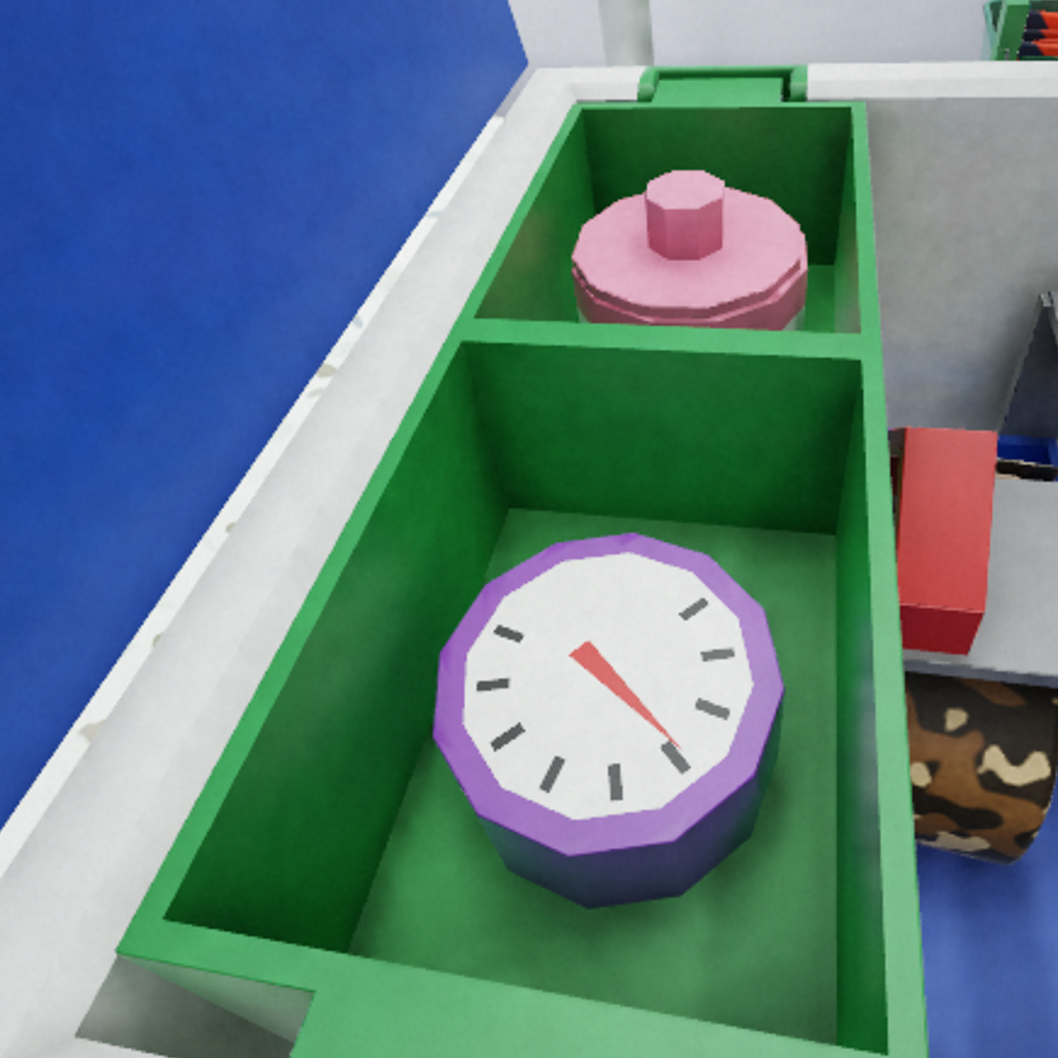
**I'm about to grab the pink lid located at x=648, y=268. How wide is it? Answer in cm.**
approx. 4.6 centimeters

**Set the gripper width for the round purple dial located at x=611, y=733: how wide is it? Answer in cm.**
approx. 4.4 centimeters

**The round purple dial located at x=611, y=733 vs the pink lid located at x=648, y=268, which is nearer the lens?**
the round purple dial

